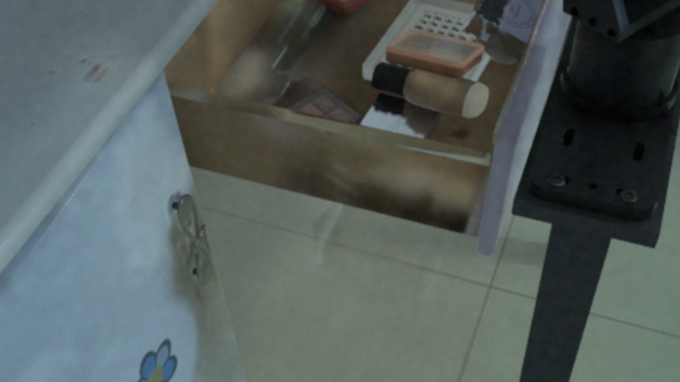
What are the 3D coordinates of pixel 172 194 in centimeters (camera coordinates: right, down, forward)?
(-13.9, 0.3, 68.0)

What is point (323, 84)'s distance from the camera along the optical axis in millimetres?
790

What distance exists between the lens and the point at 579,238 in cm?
59.5

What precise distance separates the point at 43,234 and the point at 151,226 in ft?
0.433

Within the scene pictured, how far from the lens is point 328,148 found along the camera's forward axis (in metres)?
0.644

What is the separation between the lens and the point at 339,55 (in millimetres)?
819

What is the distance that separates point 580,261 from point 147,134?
33.8 centimetres

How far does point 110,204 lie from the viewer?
59.7cm

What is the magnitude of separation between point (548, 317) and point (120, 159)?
1.189ft

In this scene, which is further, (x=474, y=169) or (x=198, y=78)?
(x=198, y=78)

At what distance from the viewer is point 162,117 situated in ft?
2.083

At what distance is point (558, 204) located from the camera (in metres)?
0.465

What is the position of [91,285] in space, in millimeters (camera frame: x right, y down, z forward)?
(-182, 69, 598)

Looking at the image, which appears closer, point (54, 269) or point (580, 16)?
point (580, 16)

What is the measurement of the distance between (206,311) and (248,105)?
24.6 cm

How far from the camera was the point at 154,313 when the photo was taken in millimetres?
700

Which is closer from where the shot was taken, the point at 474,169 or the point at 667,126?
the point at 667,126

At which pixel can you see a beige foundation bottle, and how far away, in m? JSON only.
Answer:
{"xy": [462, 95], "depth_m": 0.699}
